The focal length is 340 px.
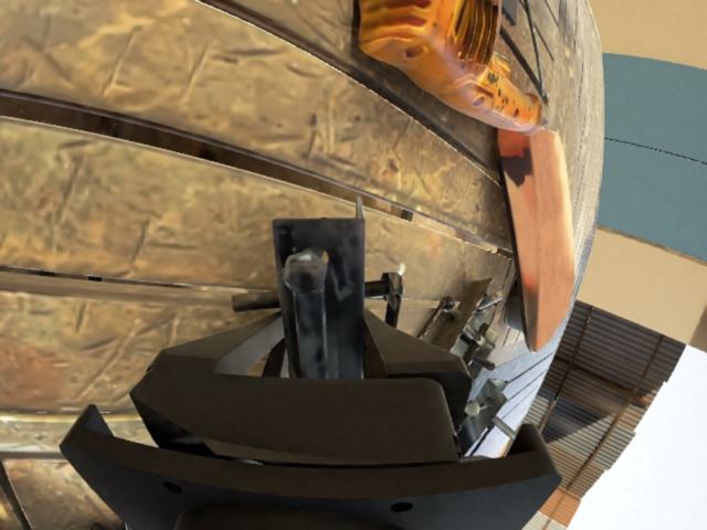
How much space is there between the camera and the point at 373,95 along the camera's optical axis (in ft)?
0.545

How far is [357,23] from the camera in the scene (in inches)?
5.65

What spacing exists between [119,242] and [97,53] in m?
0.072

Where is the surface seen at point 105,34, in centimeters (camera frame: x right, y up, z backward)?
(-8.8, 8.2, -7.7)

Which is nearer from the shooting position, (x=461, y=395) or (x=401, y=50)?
(x=461, y=395)

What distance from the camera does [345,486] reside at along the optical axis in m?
0.046

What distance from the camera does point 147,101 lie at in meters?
0.098

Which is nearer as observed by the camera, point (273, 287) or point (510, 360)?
point (273, 287)

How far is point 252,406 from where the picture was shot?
63 millimetres

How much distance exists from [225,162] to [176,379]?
769mm

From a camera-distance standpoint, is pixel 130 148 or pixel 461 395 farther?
pixel 130 148

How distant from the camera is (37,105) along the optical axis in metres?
0.394

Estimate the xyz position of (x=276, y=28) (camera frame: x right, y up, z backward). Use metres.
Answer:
(-0.034, 0.106, -0.123)

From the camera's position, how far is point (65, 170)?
3.38 inches

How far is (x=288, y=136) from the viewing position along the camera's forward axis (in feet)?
0.469

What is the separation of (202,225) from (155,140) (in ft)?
2.116

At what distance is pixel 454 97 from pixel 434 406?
0.544 feet
